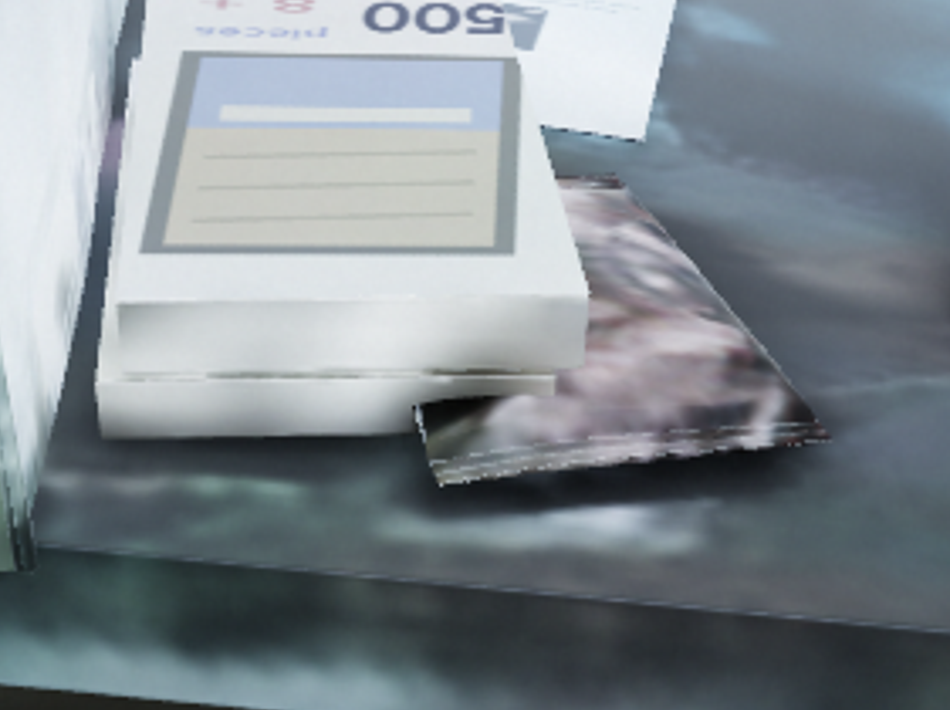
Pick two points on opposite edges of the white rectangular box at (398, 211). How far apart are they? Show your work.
Real size ≈ 12.8 cm
Edge pixels: (115, 215), (564, 210)
Apparent size = √((564 − 115)² + (215 − 210)²) = 449 px
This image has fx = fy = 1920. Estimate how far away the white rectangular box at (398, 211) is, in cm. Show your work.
Depth = focal length × real size / apparent size = 1920 × 12.8 / 449 = 54.7 cm
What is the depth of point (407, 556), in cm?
50.2
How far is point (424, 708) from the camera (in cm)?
51.8
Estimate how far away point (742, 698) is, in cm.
50.8
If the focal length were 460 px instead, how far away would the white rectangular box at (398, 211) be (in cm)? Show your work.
Depth = focal length × real size / apparent size = 460 × 12.8 / 449 = 13.1 cm
